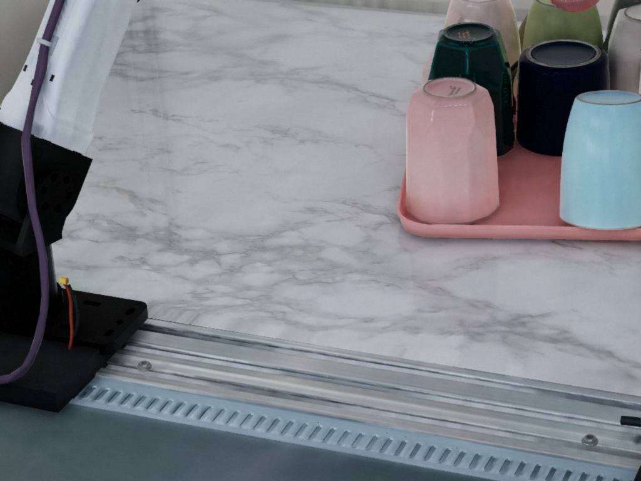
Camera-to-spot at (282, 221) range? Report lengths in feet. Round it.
5 feet.

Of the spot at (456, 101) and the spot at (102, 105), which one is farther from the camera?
The spot at (102, 105) is the farther one.

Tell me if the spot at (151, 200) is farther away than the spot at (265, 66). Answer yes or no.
no

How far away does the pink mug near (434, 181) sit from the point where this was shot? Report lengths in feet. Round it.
Roughly 5 feet from the viewpoint.

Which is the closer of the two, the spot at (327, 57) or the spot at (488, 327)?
It looks like the spot at (488, 327) is nearer.

